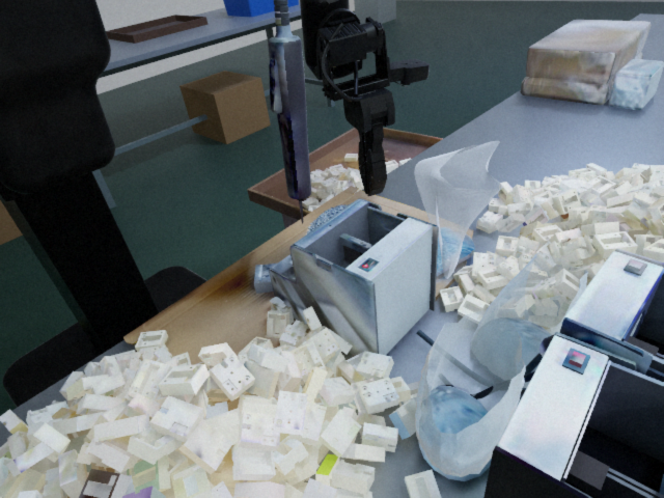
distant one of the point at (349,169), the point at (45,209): the point at (349,169)
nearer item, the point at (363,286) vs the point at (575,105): the point at (363,286)
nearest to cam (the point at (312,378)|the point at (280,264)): the point at (312,378)
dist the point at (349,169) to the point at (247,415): 82.5 cm
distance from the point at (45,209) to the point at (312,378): 71.9 cm
